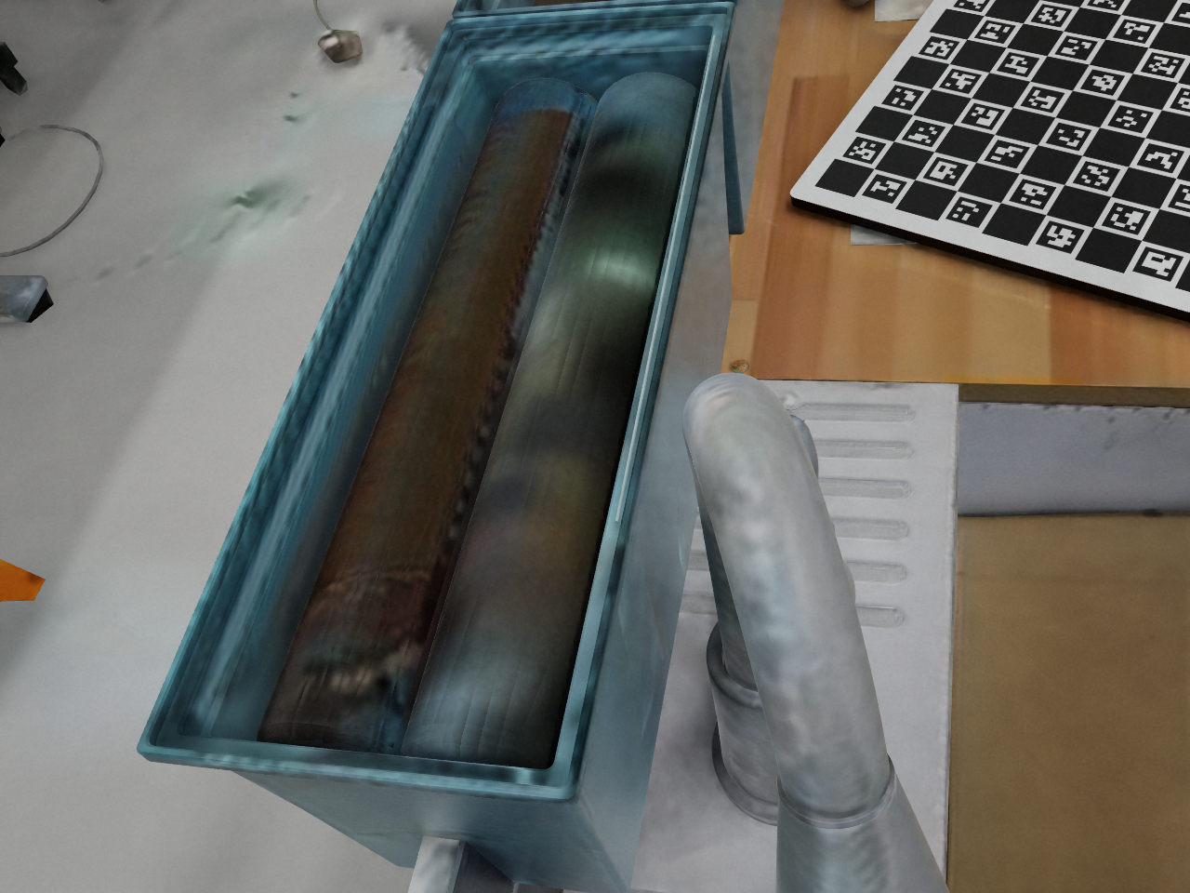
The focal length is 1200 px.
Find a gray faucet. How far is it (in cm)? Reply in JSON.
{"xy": [815, 628], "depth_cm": 19.6}
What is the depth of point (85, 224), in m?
1.691
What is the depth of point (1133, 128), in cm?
53.2
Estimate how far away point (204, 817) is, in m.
1.091
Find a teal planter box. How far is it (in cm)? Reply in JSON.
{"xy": [545, 217], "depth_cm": 36.8}
